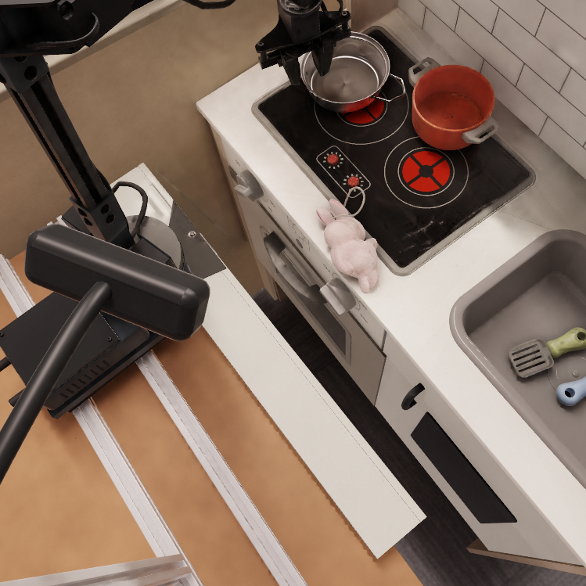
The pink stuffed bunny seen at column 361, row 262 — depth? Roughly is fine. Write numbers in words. Twenty-four inches
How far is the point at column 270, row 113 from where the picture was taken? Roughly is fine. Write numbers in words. Twenty-eight inches
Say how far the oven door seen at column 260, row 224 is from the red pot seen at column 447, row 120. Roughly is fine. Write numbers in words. Twelve inches
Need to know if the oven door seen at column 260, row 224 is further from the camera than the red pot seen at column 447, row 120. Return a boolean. True
